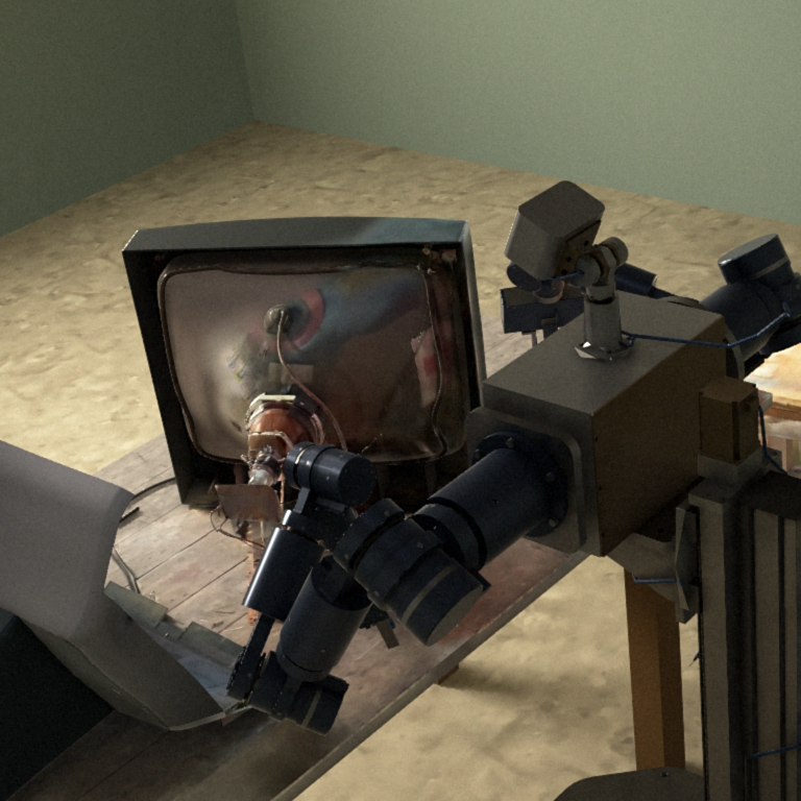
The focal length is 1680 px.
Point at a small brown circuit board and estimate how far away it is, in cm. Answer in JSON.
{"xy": [265, 503], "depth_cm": 231.9}
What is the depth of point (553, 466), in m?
1.969
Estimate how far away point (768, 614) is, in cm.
205.3
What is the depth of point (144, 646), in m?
2.048
